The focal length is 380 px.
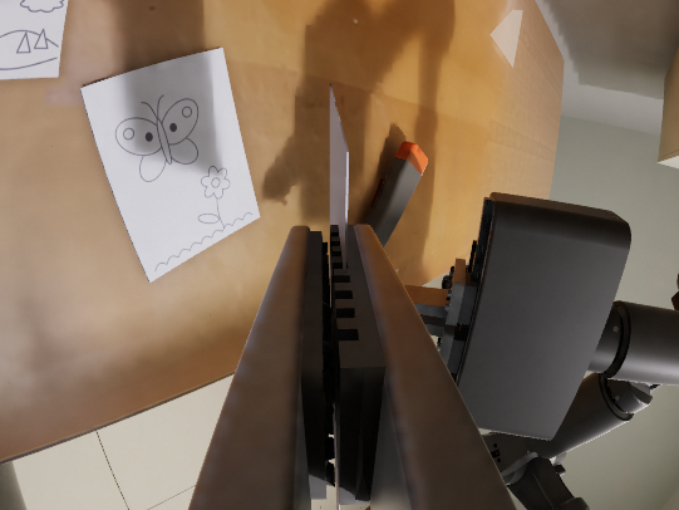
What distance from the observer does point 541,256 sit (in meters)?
0.166

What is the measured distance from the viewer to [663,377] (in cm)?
16.0

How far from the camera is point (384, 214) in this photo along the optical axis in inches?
14.05

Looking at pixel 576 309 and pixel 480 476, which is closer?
pixel 480 476

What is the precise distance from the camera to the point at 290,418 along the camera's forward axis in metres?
0.027

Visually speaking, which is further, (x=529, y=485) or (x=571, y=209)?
(x=529, y=485)

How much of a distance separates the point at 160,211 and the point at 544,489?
49.3 cm

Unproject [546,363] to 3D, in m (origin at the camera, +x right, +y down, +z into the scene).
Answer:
(0.114, 0.059, 0.182)

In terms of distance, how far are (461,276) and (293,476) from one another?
18.6 cm

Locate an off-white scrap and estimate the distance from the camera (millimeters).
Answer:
[508, 30], 580 millimeters

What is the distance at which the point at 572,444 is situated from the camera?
0.286m

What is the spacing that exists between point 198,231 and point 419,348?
0.221 metres

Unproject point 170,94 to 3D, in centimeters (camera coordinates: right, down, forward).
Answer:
(-9.6, -9.2, 19.0)

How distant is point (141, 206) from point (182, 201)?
28 millimetres

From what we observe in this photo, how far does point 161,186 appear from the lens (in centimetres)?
20.3

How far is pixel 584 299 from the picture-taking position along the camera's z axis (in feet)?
0.540

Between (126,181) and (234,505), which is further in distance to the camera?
(126,181)

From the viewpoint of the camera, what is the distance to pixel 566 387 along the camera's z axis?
0.182 meters
